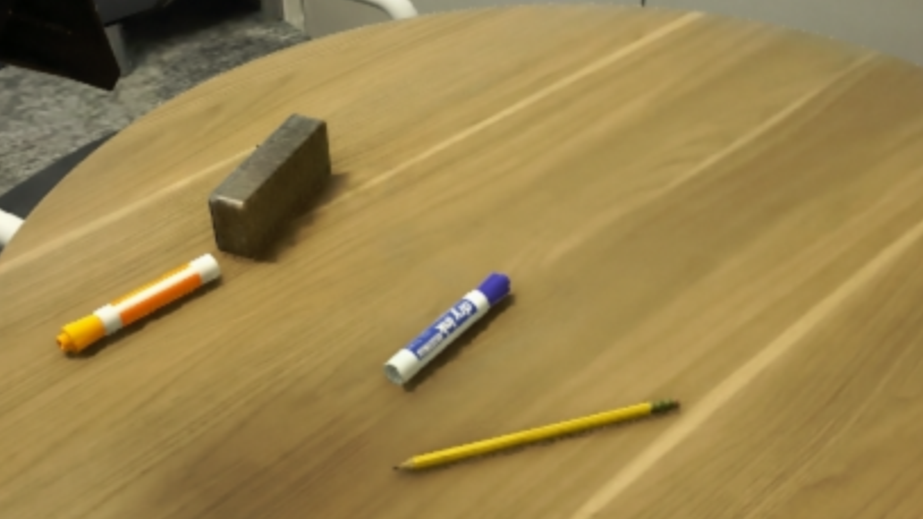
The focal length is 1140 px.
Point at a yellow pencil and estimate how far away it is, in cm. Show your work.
Location: (608, 420)
Edges: (392, 469), (680, 401)
Size in pixels = √((680 - 392)² + (469 - 401)²) = 296 px
Physical size ≈ 18.7 cm
Depth = focal length · physical size / size in pixels = 1140 · 18.7 / 296 = 72.0 cm
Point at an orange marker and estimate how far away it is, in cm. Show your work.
Location: (191, 277)
Edges: (102, 323), (215, 263)
Size in pixels = √((215 - 102)² + (323 - 263)²) = 128 px
Physical size ≈ 9.1 cm
Depth = focal length · physical size / size in pixels = 1140 · 9.1 / 128 = 81.0 cm
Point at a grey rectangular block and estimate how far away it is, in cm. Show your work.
Location: (305, 166)
Edges: (245, 159), (296, 209)
Size in pixels = √((296 - 245)² + (209 - 159)²) = 71 px
Physical size ≈ 5.6 cm
Depth = focal length · physical size / size in pixels = 1140 · 5.6 / 71 = 89.9 cm
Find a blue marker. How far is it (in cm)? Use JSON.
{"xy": [420, 354], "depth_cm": 74.2}
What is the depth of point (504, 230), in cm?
87.1
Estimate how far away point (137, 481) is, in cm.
67.7
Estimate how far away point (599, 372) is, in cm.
75.3
